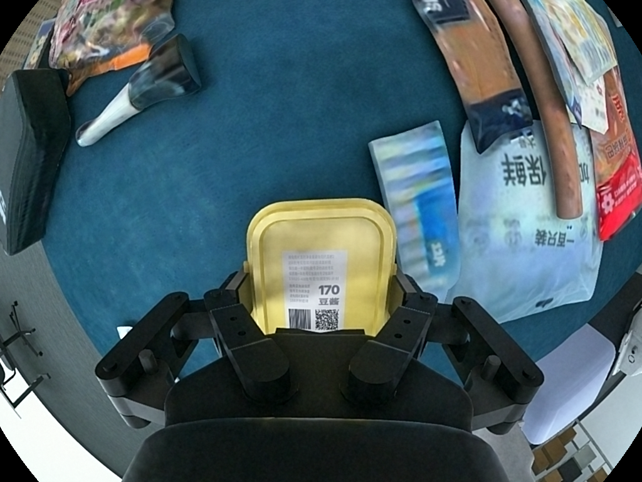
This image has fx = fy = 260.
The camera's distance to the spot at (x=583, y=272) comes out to 167 millimetres.
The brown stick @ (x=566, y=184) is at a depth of 132 millimetres.
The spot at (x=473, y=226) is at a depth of 165 millimetres.
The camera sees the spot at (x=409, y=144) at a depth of 149 millimetres.
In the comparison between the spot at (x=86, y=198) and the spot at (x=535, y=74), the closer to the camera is the spot at (x=535, y=74).
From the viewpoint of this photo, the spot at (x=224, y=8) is 131 millimetres away.
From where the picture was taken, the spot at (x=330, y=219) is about 120 millimetres away.
